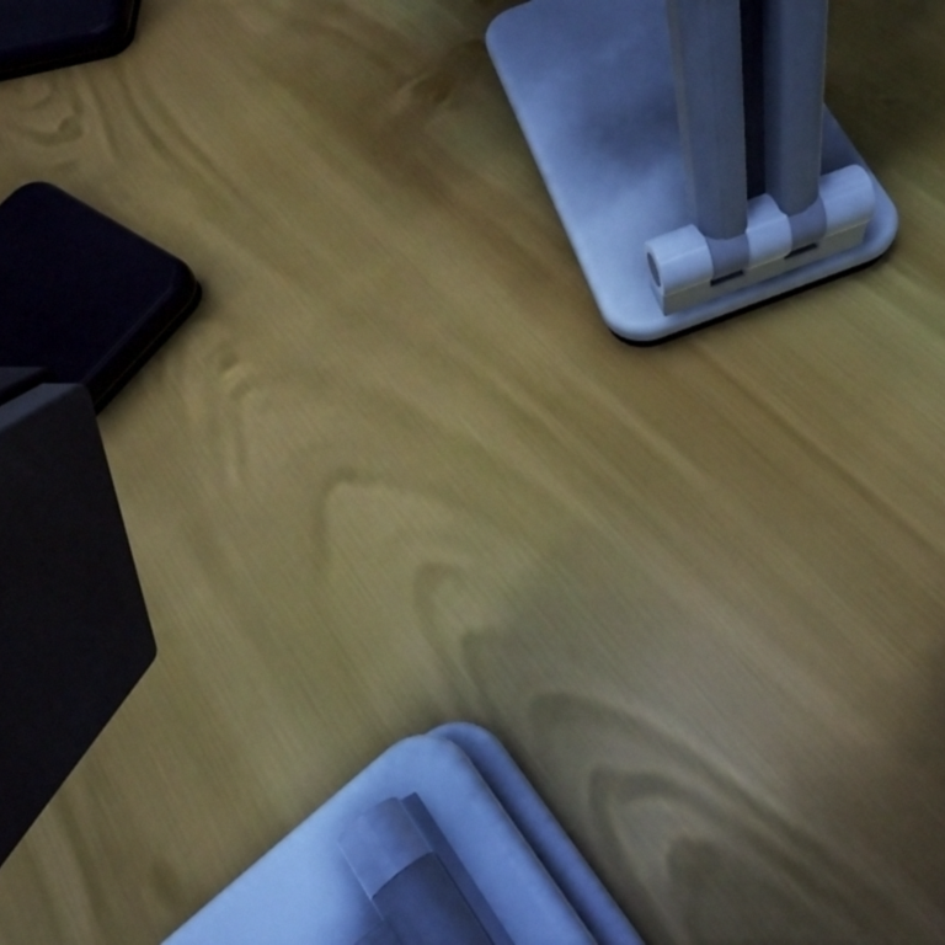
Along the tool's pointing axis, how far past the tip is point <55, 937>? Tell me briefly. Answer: Roughly 0.034 metres.
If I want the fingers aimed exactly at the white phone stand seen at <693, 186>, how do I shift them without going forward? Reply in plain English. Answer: Needs 0.021 metres right and 0.019 metres up to point at the white phone stand seen at <693, 186>.
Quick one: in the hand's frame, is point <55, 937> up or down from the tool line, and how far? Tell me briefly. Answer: It's 0.103 metres down in the gripper's frame.
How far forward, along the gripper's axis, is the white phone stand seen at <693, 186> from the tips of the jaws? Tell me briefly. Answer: Still 0.095 metres.
